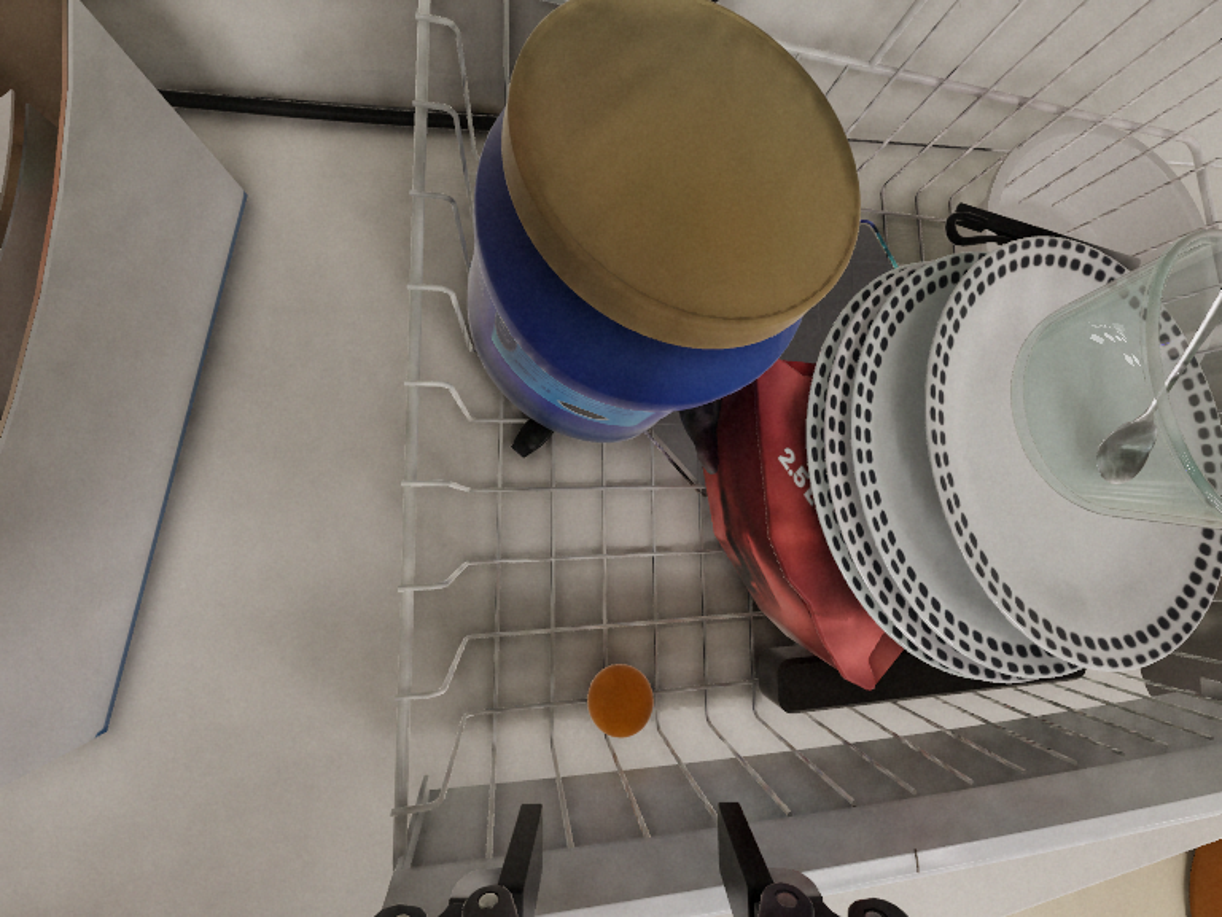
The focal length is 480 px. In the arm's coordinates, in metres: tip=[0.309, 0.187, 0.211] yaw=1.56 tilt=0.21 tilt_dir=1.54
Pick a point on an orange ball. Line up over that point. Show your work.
Orange ball: at (619, 683)
Going straight down, the gripper lands at: (571, 674)
Offset right in the image ≈ 0.022 m
Offset up in the image ≈ 0.006 m
Image right, in the arm's axes = (cos(yaw), sin(yaw)) = (cos(1.56), sin(1.56)) = (0.011, 1.000)
Image up, in the arm's axes = (-sin(yaw), cos(yaw)) = (-1.000, 0.011)
Move = offset right × image right + offset up × image up = 0.022 × (0.011, 1.000) + 0.006 × (-1.000, 0.011) = (-0.006, 0.022) m
Target = tip + move = (0.309, 0.187) + (-0.006, 0.022) = (0.303, 0.209) m
Length of the move = √((-0.006)² + 0.022²) = 0.023 m
Already lined up (within 0.02 m)? 0.023 ≥ 0.02, so no
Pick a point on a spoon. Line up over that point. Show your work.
Spoon: at (1210, 317)
Going straight down, the gripper lands at: (571, 674)
Offset right in the image ≈ 0.331 m
Offset up in the image ≈ 0.212 m
Image right, in the arm's axes = (cos(yaw), sin(yaw)) = (cos(1.56), sin(1.56)) = (0.011, 1.000)
Image up, in the arm's axes = (-sin(yaw), cos(yaw)) = (-1.000, 0.011)
Move = offset right × image right + offset up × image up = 0.331 × (0.011, 1.000) + 0.212 × (-1.000, 0.011) = (-0.208, 0.333) m
Target = tip + move = (0.309, 0.187) + (-0.208, 0.333) = (0.101, 0.520) m
Length of the move = √((-0.208)² + 0.333²) = 0.393 m
Already lined up (within 0.02 m)? 0.393 ≥ 0.02, so no
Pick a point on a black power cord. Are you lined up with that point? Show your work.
Black power cord: at (303, 110)
Going straight down, the gripper lands at: (571, 674)
Offset right in the image ≈ -0.177 m
Offset up in the image ≈ 0.358 m
Image right, in the arm's axes = (cos(yaw), sin(yaw)) = (cos(1.56), sin(1.56)) = (0.011, 1.000)
Image up, in the arm's axes = (-sin(yaw), cos(yaw)) = (-1.000, 0.011)
Move = offset right × image right + offset up × image up = -0.177 × (0.011, 1.000) + 0.358 × (-1.000, 0.011) = (-0.360, -0.173) m
Target = tip + move = (0.309, 0.187) + (-0.360, -0.173) = (-0.051, 0.014) m
Length of the move = √((-0.360)² + (-0.173)²) = 0.399 m
Lined up (within 0.02 m)? 0.399 ≥ 0.02, so no
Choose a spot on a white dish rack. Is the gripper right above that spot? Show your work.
White dish rack: at (1082, 798)
Going straight down, the gripper lands at: (571, 674)
Offset right in the image ≈ 0.239 m
Offset up in the image ≈ -0.035 m
Image right, in the arm's axes = (cos(yaw), sin(yaw)) = (cos(1.56), sin(1.56)) = (0.011, 1.000)
Image up, in the arm's axes = (-sin(yaw), cos(yaw)) = (-1.000, 0.011)
Move = offset right × image right + offset up × image up = 0.239 × (0.011, 1.000) + (-0.035) × (-1.000, 0.011) = (0.038, 0.239) m
Target = tip + move = (0.309, 0.187) + (0.038, 0.239) = (0.347, 0.426) m
Length of the move = √(0.038² + 0.239²) = 0.242 m
Lined up (within 0.02 m)? 0.242 ≥ 0.02, so no
